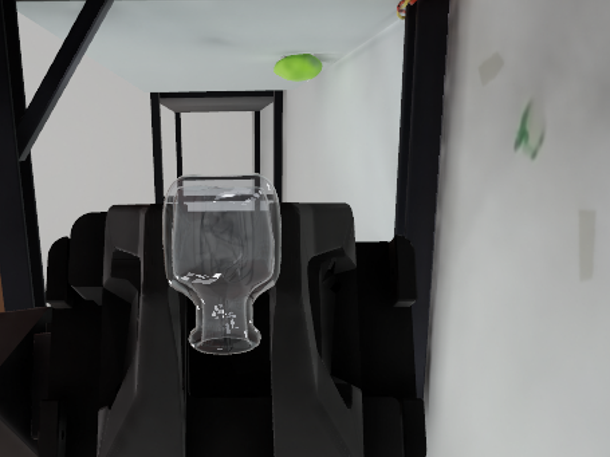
Please estimate the real-world length of the clear bottle at (x=236, y=259), taking its longest visible dimension. Answer in a sentence. -> The estimate for the length of the clear bottle at (x=236, y=259) is 2.4 cm.
Across, is the clear bottle at (x=236, y=259) bigger than 3 cm? True or false? -> false
From this vantage point, how far off is the clear bottle at (x=236, y=259)? Answer in a sentence. -> In this image, the depth of the clear bottle at (x=236, y=259) is roughly 8.6 cm.
